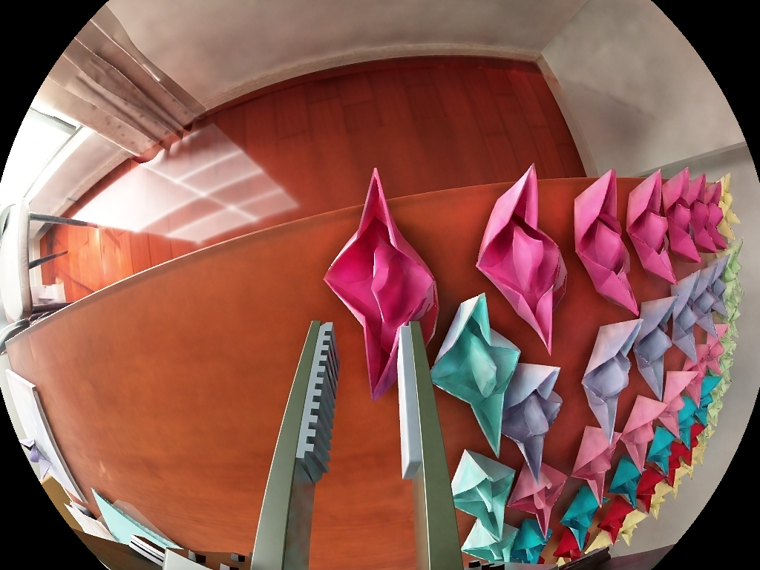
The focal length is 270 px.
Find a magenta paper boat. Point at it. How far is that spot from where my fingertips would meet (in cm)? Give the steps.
Where the fingertips would meet: at (366, 346), depth ≈ 9.6 cm
Magenta paper boat: at (384, 293), depth ≈ 9.6 cm
Ahead = object depth − fingertip depth = 9.6 − 9.6 = 0.0 cm
Right of the fingertips ≈ 0.7 cm
Down from the fingertips ≈ -1.9 cm
Total distance = √(ahead² + right² + down²) = √(0.0² + 0.7² + (-1.9)²) = 2.0 cm
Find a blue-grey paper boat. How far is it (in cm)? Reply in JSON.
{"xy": [686, 292], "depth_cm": 11.4}
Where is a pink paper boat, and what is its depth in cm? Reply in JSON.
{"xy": [523, 487], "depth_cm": 11.7}
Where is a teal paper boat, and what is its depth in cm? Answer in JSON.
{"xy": [620, 476], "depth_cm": 12.8}
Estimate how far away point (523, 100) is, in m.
0.867
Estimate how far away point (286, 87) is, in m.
0.805
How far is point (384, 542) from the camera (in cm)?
12.7
